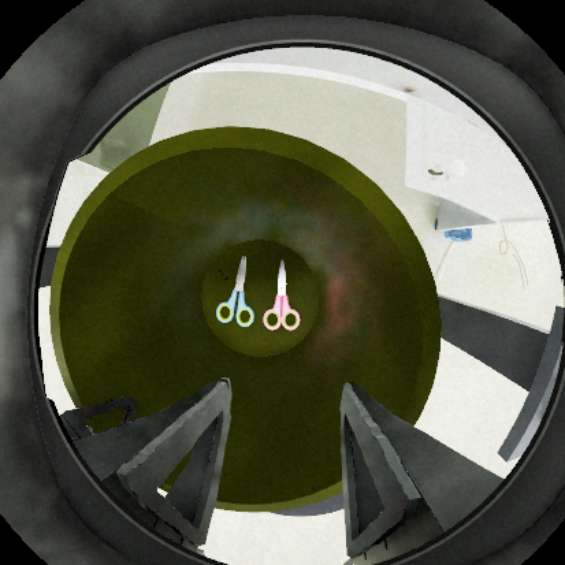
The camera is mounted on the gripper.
Could you estimate how far the scissors at [226, 320] is from the camera?
A: 2.8 inches
B: 5.1 inches
C: 16.6 inches
D: 9.2 inches
=> C
Tell me: the spot at [309, 400] or the spot at [368, 454], which is nearer the camera?
A: the spot at [309, 400]
B: the spot at [368, 454]
=> B
Please report the distance between the lens and the spot at [278, 464].
A: 4.8 inches
B: 7.5 inches
=> B
the depth at the spot at [356, 274]?
A: 34.2 inches
B: 68.1 inches
C: 17.2 inches
D: 8.7 inches
=> D
As seen in the photo, which lies farther from the camera: the spot at [173, 148] or the spot at [123, 331]?
A: the spot at [123, 331]
B: the spot at [173, 148]
=> A
Depth of the spot at [118, 311] from the viewer?
A: 4.4 inches
B: 8.4 inches
=> B
How much distance lies between the scissors at [226, 320] and the spot at [173, 148], point to point?
A: 3.7 inches
B: 6.9 inches
C: 1.9 inches
D: 13.1 inches
=> D
